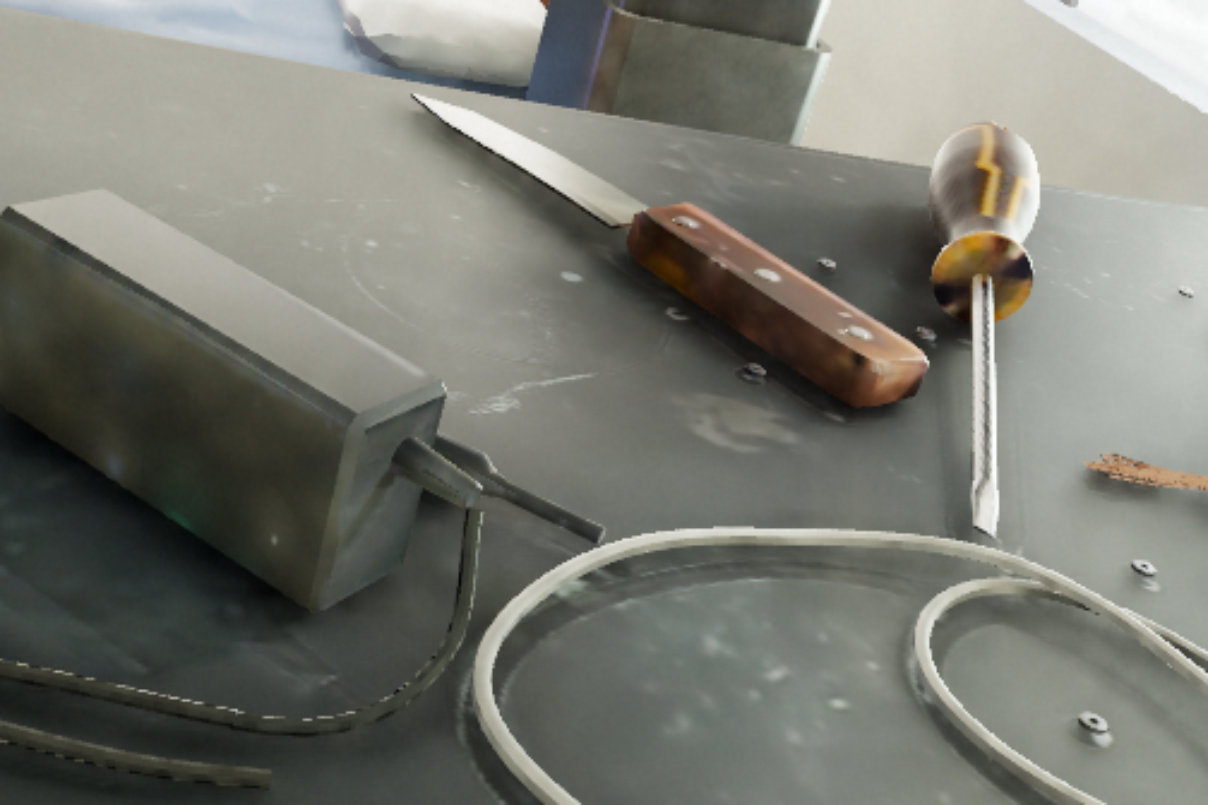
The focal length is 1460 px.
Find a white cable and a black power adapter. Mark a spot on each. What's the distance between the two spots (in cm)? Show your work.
White cable: at (560, 801), depth ≈ 23.5 cm
Black power adapter: at (313, 481), depth ≈ 25.4 cm
Difference in the image plane ≈ 6.7 cm
Depth difference = 25.4 − 23.5 = 1.9 cm
Distance = √(difference in the image plane² + depth difference²) = √(6.7² + 1.9²) = 7.0 cm
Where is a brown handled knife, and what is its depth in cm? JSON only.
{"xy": [784, 328], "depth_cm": 41.4}
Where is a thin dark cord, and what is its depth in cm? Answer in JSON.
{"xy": [193, 714], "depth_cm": 23.3}
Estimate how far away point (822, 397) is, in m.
0.41
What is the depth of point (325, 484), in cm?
25.3
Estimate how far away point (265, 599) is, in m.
0.27
